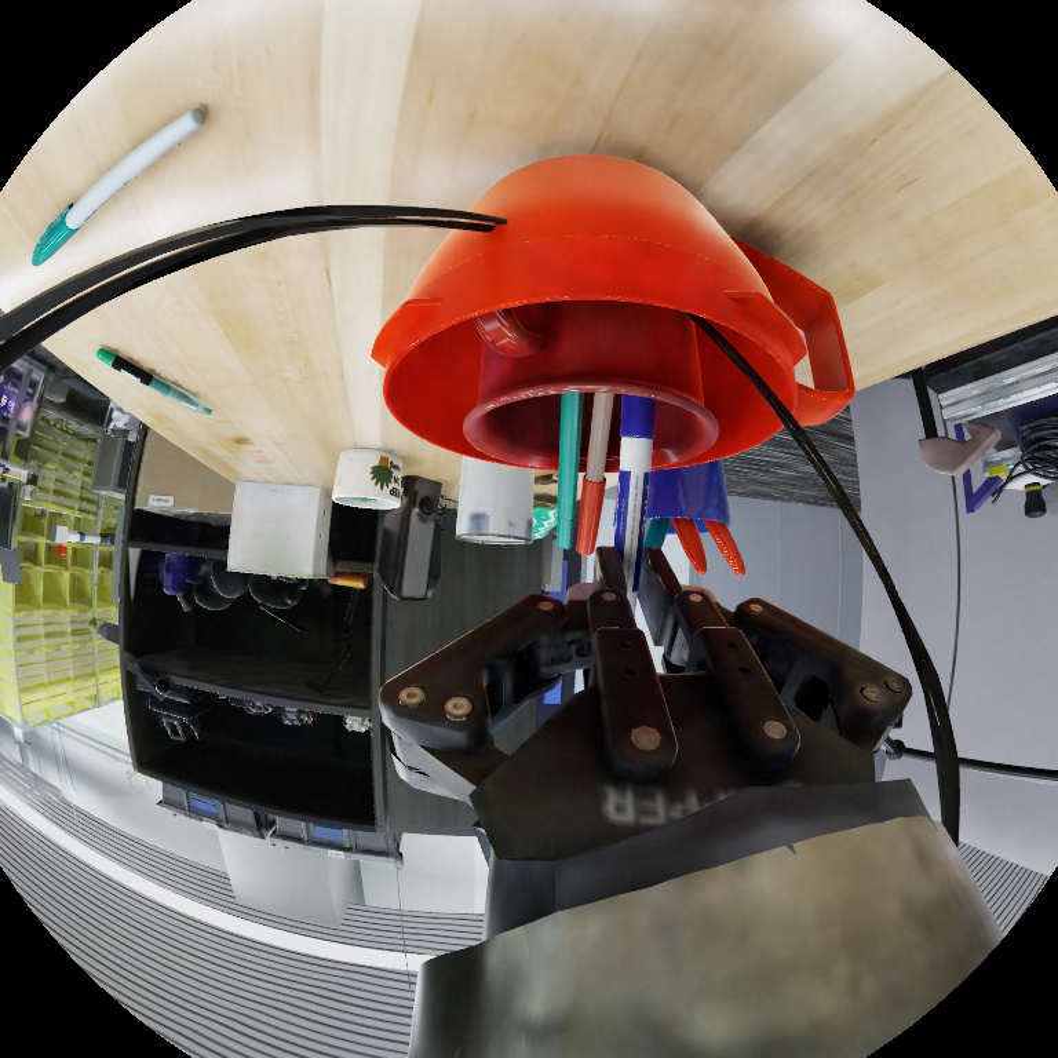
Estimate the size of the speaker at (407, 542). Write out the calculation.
Real size: about 17.0 cm
Endpoints: (400, 600), (416, 475)
Size in the image = sqrt((416 - 400)^2 + (600 - 475)^2) = 126 px
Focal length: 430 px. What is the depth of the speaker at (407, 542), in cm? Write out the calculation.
Depth = focal length * real size / size in the image = 430 * 17.0 / 126 = 58.0 cm
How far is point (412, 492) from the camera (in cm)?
56.5
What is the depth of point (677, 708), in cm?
8.2
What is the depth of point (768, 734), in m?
0.06
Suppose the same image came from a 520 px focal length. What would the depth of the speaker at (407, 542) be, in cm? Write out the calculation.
Depth = focal length * real size / size in the image = 520 * 17.0 / 126 = 70.2 cm
